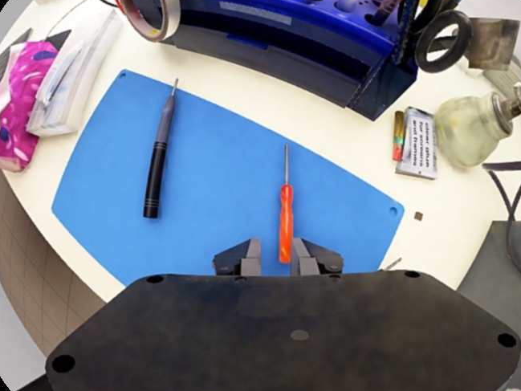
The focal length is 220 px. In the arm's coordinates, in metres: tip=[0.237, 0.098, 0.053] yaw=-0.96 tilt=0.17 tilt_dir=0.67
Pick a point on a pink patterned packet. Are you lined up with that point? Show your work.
Pink patterned packet: pixel (22, 154)
Going straight down, the gripper lands at: (275, 251)
Error right in the picture ~ -0.336 m
Error up in the picture ~ 0.096 m
Picture right, in the arm's axes = (cos(yaw), sin(yaw)) = (cos(-0.96), sin(-0.96)) = (0.574, -0.819)
Picture up, in the arm's axes = (-sin(yaw), cos(yaw)) = (0.819, 0.574)
Move = error right * picture right + error up * picture up = -0.336 * (0.574, -0.819) + 0.096 * (0.819, 0.574) = (-0.114, 0.330) m
New position = tip + move = (0.237, 0.098) + (-0.114, 0.330) = (0.123, 0.428) m
Distance to move = sqrt((-0.114)**2 + 0.330**2) = 0.349 m
Lined up (within 0.02 m)? 0.349 >= 0.02, so no
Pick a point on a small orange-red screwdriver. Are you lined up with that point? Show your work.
Small orange-red screwdriver: pixel (286, 238)
Going straight down, the gripper lands at: (275, 251)
Error right in the picture ~ 0.008 m
Error up in the picture ~ 0.011 m
Picture right, in the arm's axes = (cos(yaw), sin(yaw)) = (cos(-0.96), sin(-0.96)) = (0.574, -0.819)
Picture up, in the arm's axes = (-sin(yaw), cos(yaw)) = (0.819, 0.574)
Move = error right * picture right + error up * picture up = 0.008 * (0.574, -0.819) + 0.011 * (0.819, 0.574) = (0.014, 0.000) m
New position = tip + move = (0.237, 0.098) + (0.014, 0.000) = (0.251, 0.098) m
Distance to move = sqrt(0.014**2 + 0.000**2) = 0.014 m
Lined up (within 0.02 m)? 0.014 < 0.02, so yes
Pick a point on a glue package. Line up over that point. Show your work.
Glue package: pixel (418, 126)
Going straight down, the gripper lands at: (275, 251)
Error right in the picture ~ 0.138 m
Error up in the picture ~ 0.111 m
Picture right, in the arm's axes = (cos(yaw), sin(yaw)) = (cos(-0.96), sin(-0.96)) = (0.574, -0.819)
Picture up, in the arm's axes = (-sin(yaw), cos(yaw)) = (0.819, 0.574)
Move = error right * picture right + error up * picture up = 0.138 * (0.574, -0.819) + 0.111 * (0.819, 0.574) = (0.170, -0.049) m
New position = tip + move = (0.237, 0.098) + (0.170, -0.049) = (0.407, 0.049) m
Distance to move = sqrt(0.170**2 + (-0.049)**2) = 0.177 m
Lined up before moving (within 0.02 m)? 0.177 >= 0.02, so no
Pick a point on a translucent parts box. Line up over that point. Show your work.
Translucent parts box: pixel (67, 103)
Going straight down, the gripper lands at: (275, 251)
Error right in the picture ~ -0.224 m
Error up in the picture ~ 0.140 m
Picture right, in the arm's axes = (cos(yaw), sin(yaw)) = (cos(-0.96), sin(-0.96)) = (0.574, -0.819)
Picture up, in the arm's axes = (-sin(yaw), cos(yaw)) = (0.819, 0.574)
Move = error right * picture right + error up * picture up = -0.224 * (0.574, -0.819) + 0.140 * (0.819, 0.574) = (-0.014, 0.264) m
New position = tip + move = (0.237, 0.098) + (-0.014, 0.264) = (0.223, 0.362) m
Distance to move = sqrt((-0.014)**2 + 0.264**2) = 0.264 m
Lined up before moving (within 0.02 m)? 0.264 >= 0.02, so no
